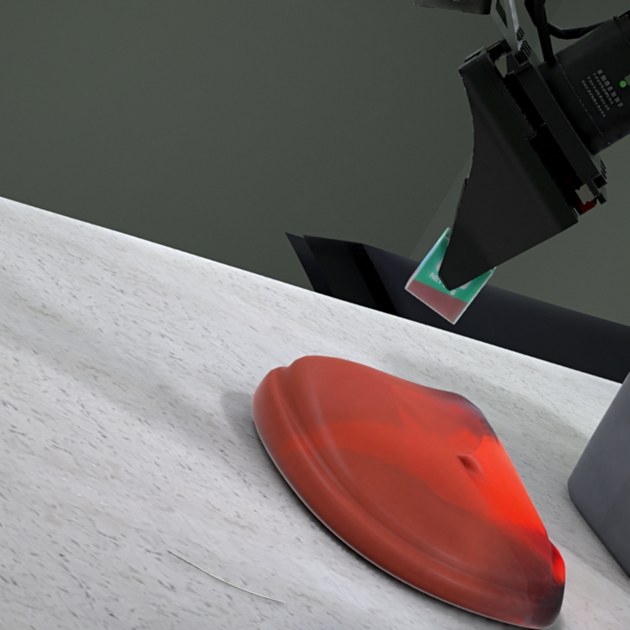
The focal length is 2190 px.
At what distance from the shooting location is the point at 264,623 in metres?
1.031

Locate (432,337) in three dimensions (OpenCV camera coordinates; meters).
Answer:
(0.094, 0.018, 1.748)

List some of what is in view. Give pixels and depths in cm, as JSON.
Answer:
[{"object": "green solder box", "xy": [438, 300], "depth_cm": 117.6}]

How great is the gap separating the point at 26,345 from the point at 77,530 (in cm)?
21.8

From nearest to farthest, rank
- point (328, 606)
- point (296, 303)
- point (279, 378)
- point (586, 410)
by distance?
point (328, 606) < point (279, 378) < point (296, 303) < point (586, 410)

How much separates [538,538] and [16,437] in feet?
1.133

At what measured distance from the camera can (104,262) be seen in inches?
56.68

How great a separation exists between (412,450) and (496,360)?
0.549 m

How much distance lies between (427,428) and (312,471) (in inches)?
4.06

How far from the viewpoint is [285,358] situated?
4.797ft

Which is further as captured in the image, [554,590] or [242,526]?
[554,590]

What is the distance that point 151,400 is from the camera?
48.73 inches

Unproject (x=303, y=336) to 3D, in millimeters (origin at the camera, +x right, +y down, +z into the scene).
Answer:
(-8, 15, 1540)

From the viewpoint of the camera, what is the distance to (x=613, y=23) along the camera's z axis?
1140 mm

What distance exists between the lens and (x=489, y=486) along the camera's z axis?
1.283m

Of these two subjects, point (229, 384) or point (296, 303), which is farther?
point (296, 303)

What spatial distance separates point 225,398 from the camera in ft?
4.311

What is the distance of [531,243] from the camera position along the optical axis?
1148 mm
